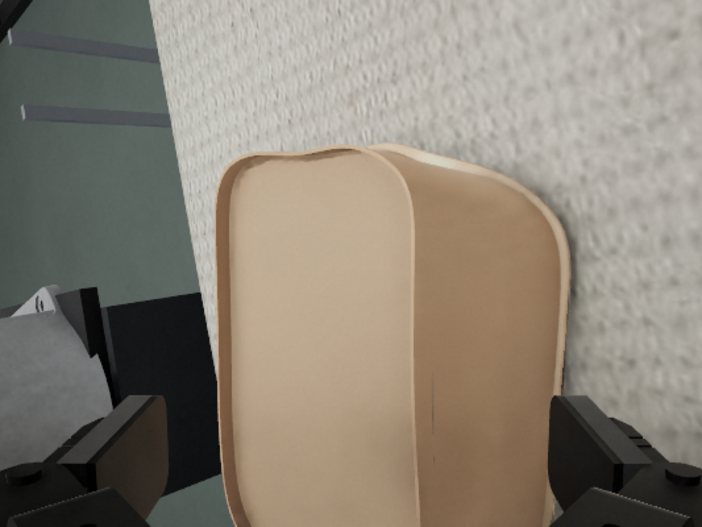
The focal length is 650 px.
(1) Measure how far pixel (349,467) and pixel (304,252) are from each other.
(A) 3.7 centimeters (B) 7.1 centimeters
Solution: B
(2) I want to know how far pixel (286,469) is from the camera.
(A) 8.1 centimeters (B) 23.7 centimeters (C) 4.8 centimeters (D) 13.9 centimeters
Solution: B
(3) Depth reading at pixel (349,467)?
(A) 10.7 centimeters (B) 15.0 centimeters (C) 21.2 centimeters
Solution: C
